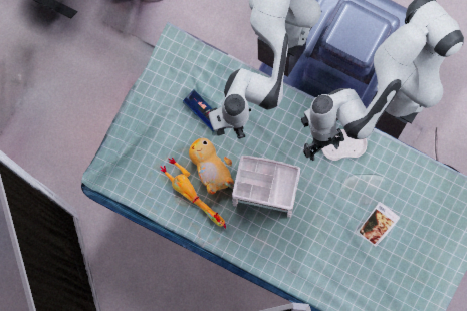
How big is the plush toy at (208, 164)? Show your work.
Actual size ≈ 20.0 cm
Endpoints: (194, 141), (223, 188)
Size in pixels = √((223 - 194)² + (188 - 141)²) = 55 px
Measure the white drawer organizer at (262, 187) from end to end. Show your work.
Actual size ≈ 22.1 cm
Endpoints: (236, 178), (296, 191)
Size in pixels = √((296 - 236)² + (191 - 178)²) = 61 px
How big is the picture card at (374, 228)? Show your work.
Actual size ≈ 14.1 cm
Endpoints: (366, 240), (389, 209)
Size in pixels = √((389 - 366)² + (240 - 209)²) = 39 px
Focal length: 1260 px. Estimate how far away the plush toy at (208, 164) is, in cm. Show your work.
Depth = focal length · actual size / size in pixels = 1260 · 20.0 / 55 = 458.2 cm
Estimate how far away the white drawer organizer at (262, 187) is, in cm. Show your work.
Depth = focal length · actual size / size in pixels = 1260 · 22.1 / 61 = 456.5 cm
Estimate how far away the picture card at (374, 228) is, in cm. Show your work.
Depth = focal length · actual size / size in pixels = 1260 · 14.1 / 39 = 455.5 cm
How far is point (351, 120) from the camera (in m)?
4.109
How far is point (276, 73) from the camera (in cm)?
406.1
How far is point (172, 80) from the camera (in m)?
4.713
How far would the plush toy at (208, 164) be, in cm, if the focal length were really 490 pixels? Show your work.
Depth = focal length · actual size / size in pixels = 490 · 20.0 / 55 = 178.2 cm
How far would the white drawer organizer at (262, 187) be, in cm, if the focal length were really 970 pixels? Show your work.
Depth = focal length · actual size / size in pixels = 970 · 22.1 / 61 = 351.4 cm
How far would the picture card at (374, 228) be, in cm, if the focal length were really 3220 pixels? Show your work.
Depth = focal length · actual size / size in pixels = 3220 · 14.1 / 39 = 1164.2 cm
